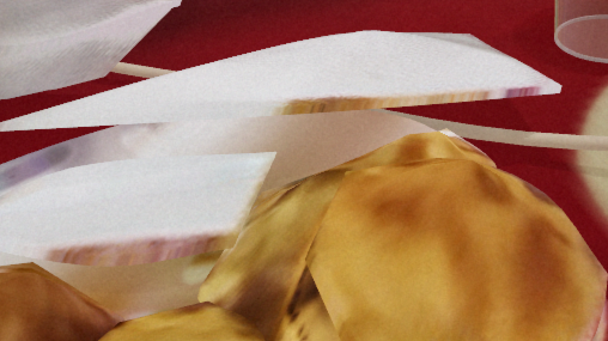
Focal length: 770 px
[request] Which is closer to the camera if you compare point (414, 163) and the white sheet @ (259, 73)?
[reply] Point (414, 163).
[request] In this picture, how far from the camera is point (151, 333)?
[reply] 208 mm.
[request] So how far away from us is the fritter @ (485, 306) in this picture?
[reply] 191 mm.
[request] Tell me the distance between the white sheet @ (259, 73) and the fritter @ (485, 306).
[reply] 140 mm.
